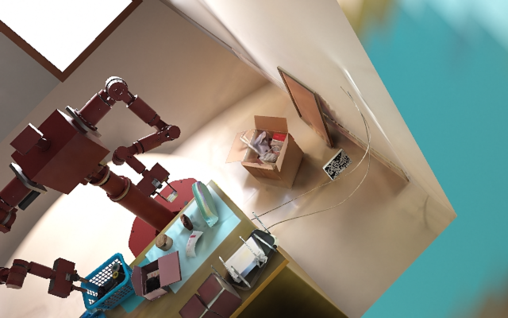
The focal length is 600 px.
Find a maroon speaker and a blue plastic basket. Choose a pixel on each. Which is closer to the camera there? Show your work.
Maroon speaker: at (223, 304), depth ≈ 229.0 cm
Blue plastic basket: at (90, 285), depth ≈ 270.1 cm
Depths: 229.0 < 270.1
Closer to the camera: maroon speaker
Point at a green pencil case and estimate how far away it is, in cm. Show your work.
Pixel: (205, 203)
Edges: (197, 181), (213, 224)
Span in pixels = √((213 − 197)² + (224 − 181)²) = 46 px
Physical span ≈ 20.4 cm
Distance from the camera = focal length × physical span / span in pixels = 600 × 20.4 / 46 = 266.1 cm
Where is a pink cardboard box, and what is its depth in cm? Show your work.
Pixel: (171, 267)
Edges: (133, 286), (180, 270)
Span in pixels = √((180 − 133)² + (286 − 270)²) = 50 px
Physical span ≈ 21.6 cm
Distance from the camera = focal length × physical span / span in pixels = 600 × 21.6 / 50 = 259.2 cm
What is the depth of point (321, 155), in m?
3.495
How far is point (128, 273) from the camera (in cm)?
263.6
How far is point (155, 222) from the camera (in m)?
3.288
